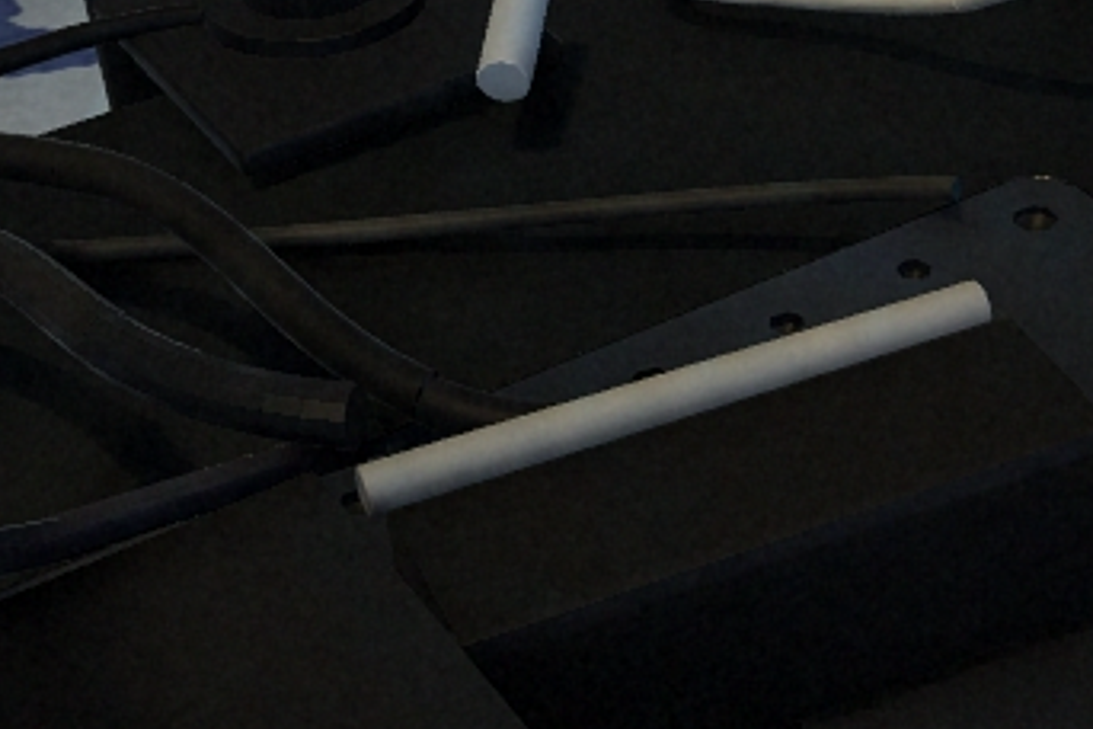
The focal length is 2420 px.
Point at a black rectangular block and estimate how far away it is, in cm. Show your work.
Position in the image: (775, 497)
Edges: (704, 361), (811, 715)
Size in the image = sqrt((811 - 704)**2 + (715 - 361)**2) = 370 px
Actual size ~ 4.8 cm
Depth = focal length * actual size / size in the image = 2420 * 4.8 / 370 = 31.4 cm
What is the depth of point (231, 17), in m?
0.476
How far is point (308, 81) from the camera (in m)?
0.463
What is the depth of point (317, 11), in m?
0.474
